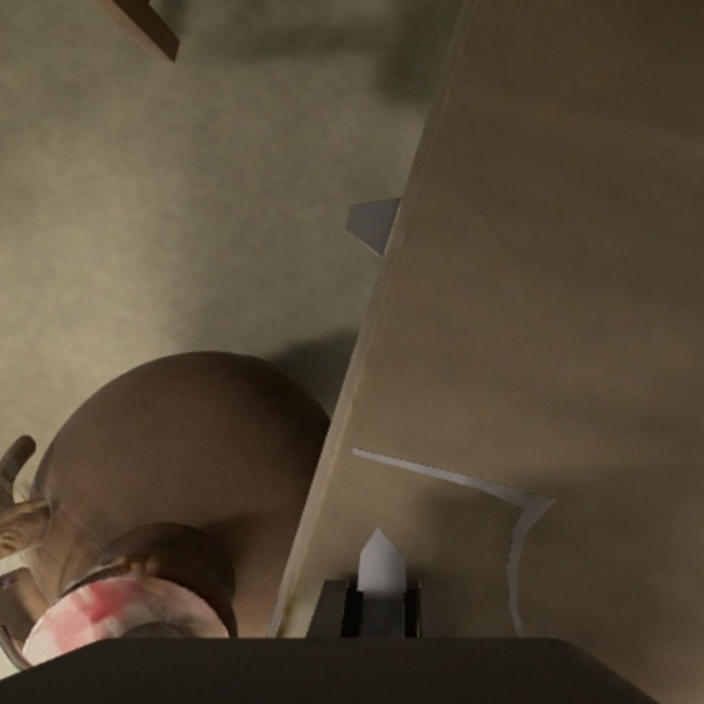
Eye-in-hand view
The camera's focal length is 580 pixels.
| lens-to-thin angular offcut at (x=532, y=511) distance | 10.8 cm |
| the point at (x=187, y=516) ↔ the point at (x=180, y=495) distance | 1.8 cm |
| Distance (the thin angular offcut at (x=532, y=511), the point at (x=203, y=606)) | 38.1 cm |
